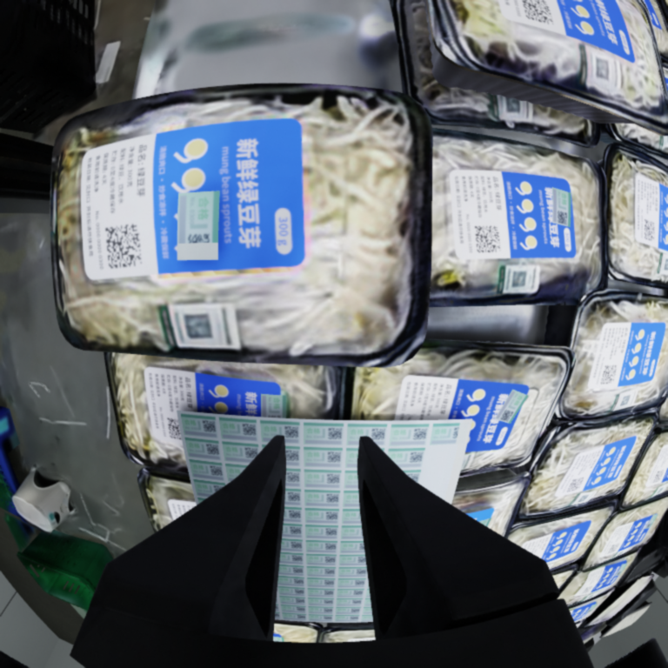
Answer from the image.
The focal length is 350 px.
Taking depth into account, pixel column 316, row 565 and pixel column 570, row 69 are 40 centimeters apart.
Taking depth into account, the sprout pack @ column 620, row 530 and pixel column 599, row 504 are 11 centimeters apart.
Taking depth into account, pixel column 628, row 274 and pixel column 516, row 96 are 18 centimeters apart.
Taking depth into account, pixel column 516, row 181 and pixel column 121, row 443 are 36 centimeters apart.
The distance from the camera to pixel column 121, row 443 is 24 centimeters.
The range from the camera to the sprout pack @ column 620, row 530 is 31 centimeters.
